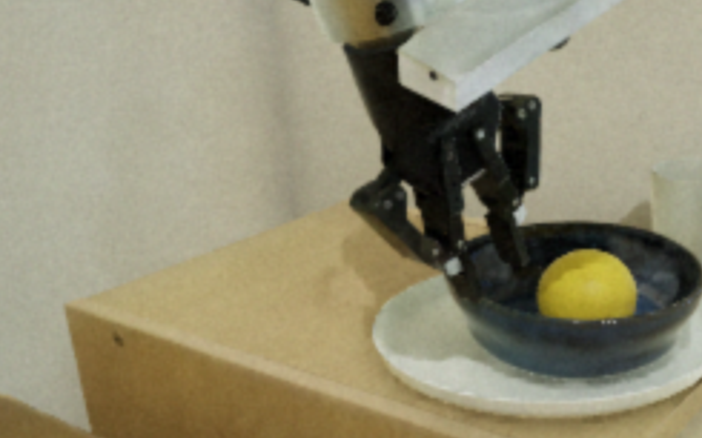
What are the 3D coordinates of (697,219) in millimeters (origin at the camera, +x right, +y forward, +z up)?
(288, 723, 0)

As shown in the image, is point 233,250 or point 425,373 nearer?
point 425,373

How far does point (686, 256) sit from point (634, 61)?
0.349 m

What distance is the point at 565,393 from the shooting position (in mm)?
582

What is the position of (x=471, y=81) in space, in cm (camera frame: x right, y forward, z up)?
(5.4, 39.8, 6.1)

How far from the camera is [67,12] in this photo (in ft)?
3.384

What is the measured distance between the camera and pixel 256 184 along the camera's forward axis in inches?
49.97

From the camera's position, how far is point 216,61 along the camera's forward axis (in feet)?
3.911

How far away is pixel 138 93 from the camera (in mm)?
1111

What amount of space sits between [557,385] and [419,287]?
0.194 m

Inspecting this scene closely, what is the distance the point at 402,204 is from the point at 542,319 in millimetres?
127

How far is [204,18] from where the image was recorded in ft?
3.841

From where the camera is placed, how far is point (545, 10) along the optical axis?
42.3cm

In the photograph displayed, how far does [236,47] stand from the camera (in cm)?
121.4

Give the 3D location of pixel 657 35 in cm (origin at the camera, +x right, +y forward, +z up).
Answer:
(31.3, 90.1, 18.7)

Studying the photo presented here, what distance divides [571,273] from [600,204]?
400mm

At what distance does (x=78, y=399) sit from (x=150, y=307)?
33.9cm

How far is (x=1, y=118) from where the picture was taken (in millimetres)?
989

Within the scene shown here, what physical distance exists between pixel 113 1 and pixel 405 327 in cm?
58.3
